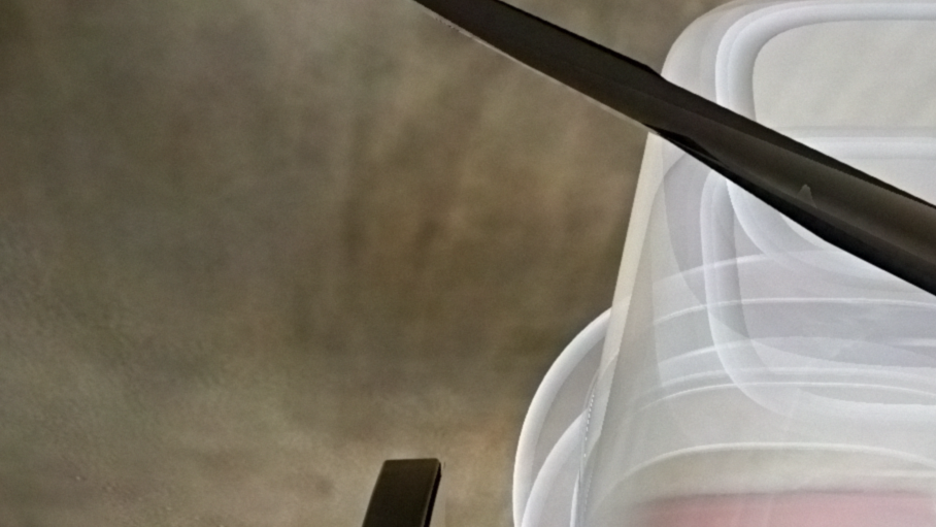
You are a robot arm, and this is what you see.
What is the two-direction offset between the gripper axis and the spot at pixel (267, 343)?
Answer:
72 millimetres to the left, 11 millimetres up
What distance along the pointing axis separates the jaws from the spot at pixel (267, 343)?
Answer:
29 millimetres
Tell me how much farther the gripper must advance to line up with the spot at pixel (24, 413).
Answer:
48 millimetres
You're trying to reach the spot at pixel (356, 417). Move left or right?
Answer:
Left
Estimate how far the spot at pixel (24, 413) sits to the left or right of the gripper tips.
Answer:
118 millimetres to the left
